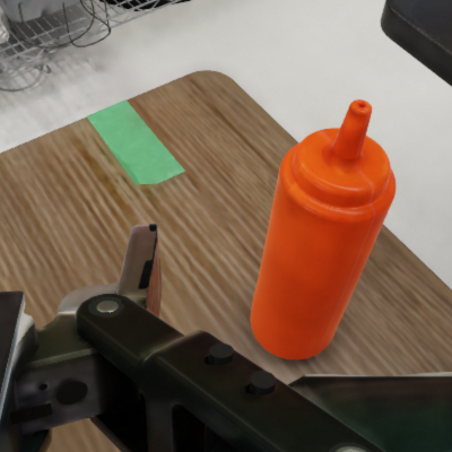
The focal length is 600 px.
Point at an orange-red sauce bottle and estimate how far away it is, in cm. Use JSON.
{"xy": [311, 201], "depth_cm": 17.0}
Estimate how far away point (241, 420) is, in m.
0.084
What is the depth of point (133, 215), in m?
0.276
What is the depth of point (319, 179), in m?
0.167
